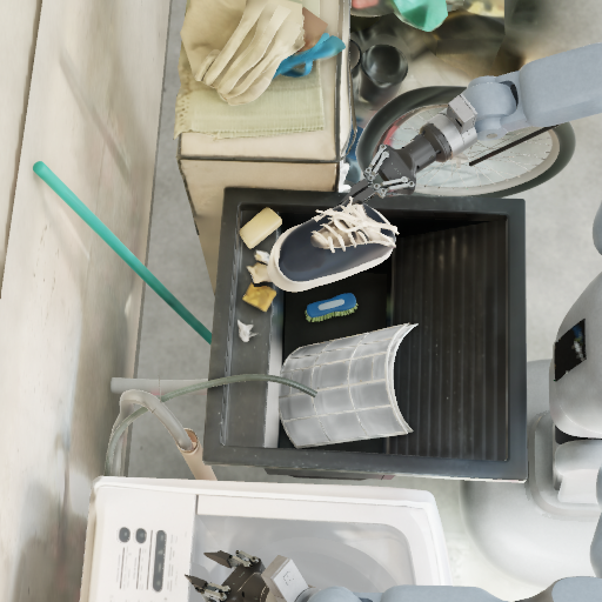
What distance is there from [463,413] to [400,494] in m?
0.282

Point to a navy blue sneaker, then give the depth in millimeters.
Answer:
(301,262), 1843 millimeters

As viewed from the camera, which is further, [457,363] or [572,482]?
[572,482]

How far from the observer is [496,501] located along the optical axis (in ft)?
9.297

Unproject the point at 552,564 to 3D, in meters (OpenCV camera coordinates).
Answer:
(0.587, 0.617, 2.791)

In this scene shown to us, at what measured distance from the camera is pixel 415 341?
2430mm

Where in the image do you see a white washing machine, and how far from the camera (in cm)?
[158, 549], 202.6 cm

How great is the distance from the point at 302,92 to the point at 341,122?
102 millimetres

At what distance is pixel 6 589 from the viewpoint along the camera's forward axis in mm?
2004

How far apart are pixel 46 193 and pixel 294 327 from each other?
704mm

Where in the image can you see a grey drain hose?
[165,416]

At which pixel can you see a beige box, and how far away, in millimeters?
[329, 169], 2338 millimeters

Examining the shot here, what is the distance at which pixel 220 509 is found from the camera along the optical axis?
2.068 m

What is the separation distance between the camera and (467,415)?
232.6 centimetres

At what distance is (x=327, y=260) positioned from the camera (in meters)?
1.861

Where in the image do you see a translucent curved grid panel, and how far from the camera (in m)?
(341,394), 2.412 m

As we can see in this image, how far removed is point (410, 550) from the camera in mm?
2077

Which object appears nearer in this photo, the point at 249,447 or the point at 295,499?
the point at 295,499

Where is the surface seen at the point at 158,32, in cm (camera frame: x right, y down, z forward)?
(-39.7, -74.7, 332.1)

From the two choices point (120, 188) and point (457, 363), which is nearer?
point (457, 363)

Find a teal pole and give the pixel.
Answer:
(124,254)

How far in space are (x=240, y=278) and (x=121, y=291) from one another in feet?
2.030

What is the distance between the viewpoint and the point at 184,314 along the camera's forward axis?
2677mm
